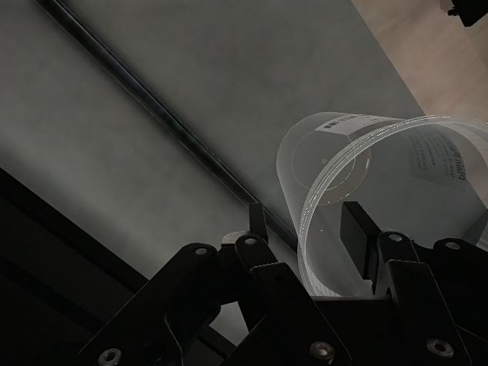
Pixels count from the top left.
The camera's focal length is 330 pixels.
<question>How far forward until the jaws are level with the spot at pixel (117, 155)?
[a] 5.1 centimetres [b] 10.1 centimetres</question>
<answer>[b] 10.1 centimetres</answer>
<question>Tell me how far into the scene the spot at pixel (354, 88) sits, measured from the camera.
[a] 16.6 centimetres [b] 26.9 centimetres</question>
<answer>[b] 26.9 centimetres</answer>
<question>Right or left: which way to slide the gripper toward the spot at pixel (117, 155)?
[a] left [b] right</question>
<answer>[a] left</answer>
